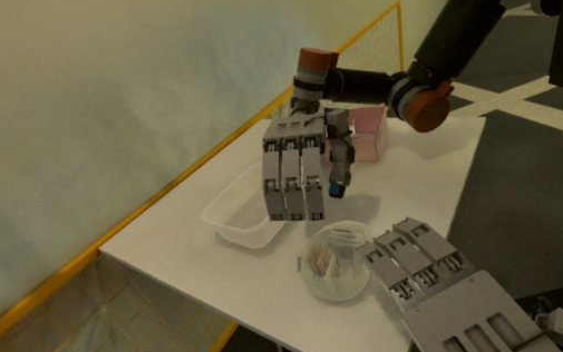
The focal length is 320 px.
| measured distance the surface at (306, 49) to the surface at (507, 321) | 0.59 m |
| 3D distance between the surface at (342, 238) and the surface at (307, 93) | 0.33 m |
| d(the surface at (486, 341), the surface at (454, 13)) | 0.61 m |
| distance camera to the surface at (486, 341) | 0.31 m |
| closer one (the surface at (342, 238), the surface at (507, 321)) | the surface at (507, 321) |
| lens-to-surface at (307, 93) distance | 0.72 m |
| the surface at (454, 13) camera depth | 0.66 m |
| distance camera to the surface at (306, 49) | 0.70 m |
